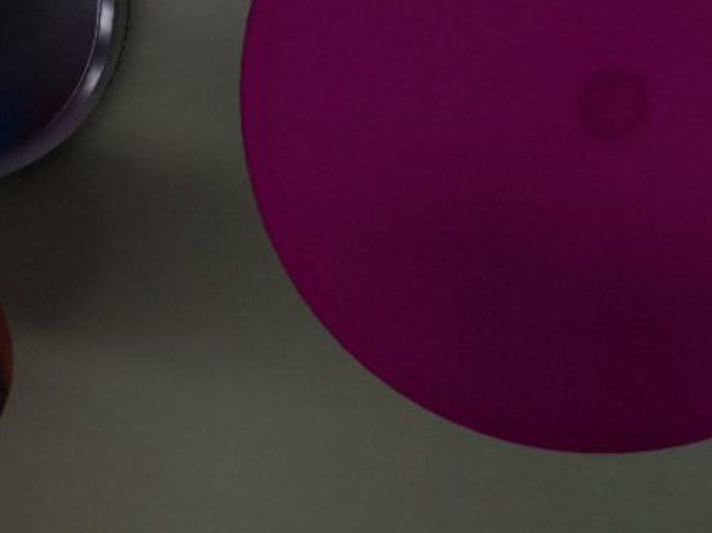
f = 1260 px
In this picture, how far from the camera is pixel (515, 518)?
0.525 m
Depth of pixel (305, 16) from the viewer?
0.124 m
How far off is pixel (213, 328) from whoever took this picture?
0.508 m
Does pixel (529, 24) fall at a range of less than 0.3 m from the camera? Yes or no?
yes
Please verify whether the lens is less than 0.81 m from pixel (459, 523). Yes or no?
yes
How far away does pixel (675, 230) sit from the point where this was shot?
0.130 m
